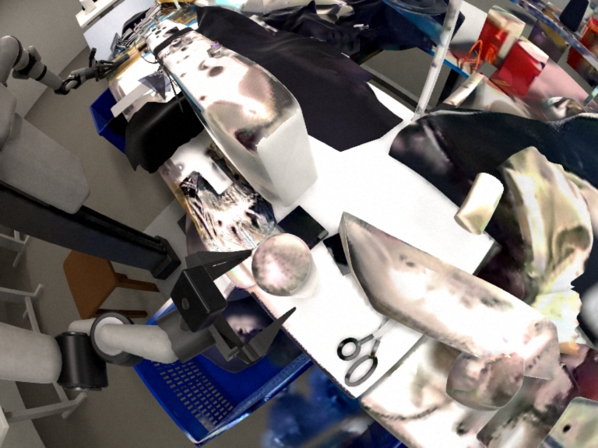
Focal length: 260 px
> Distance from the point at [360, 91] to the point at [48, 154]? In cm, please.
74.9 cm
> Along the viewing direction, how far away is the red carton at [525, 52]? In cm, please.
40.0 cm
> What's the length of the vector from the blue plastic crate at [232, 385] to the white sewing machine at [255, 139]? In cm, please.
119.2 cm
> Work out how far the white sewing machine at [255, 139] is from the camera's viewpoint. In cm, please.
32.2 cm
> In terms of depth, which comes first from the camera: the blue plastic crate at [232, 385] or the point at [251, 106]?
The point at [251, 106]
